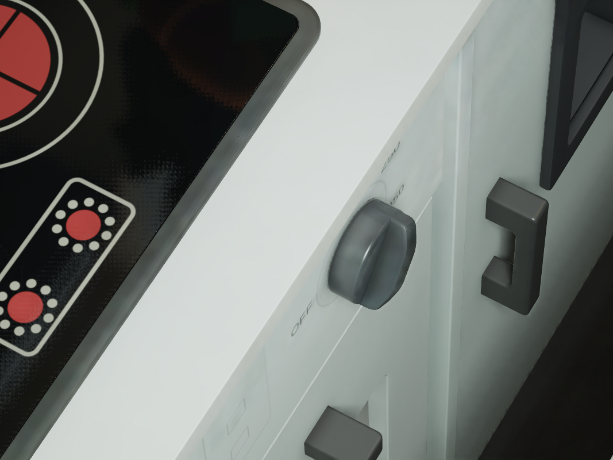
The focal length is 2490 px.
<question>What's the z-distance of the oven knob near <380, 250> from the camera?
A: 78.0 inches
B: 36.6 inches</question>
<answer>B: 36.6 inches</answer>
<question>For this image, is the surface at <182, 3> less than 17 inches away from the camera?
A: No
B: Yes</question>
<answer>A: No</answer>
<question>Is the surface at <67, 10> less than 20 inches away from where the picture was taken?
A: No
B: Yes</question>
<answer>A: No</answer>
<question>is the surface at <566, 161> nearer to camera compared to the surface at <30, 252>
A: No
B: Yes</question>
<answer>A: No</answer>
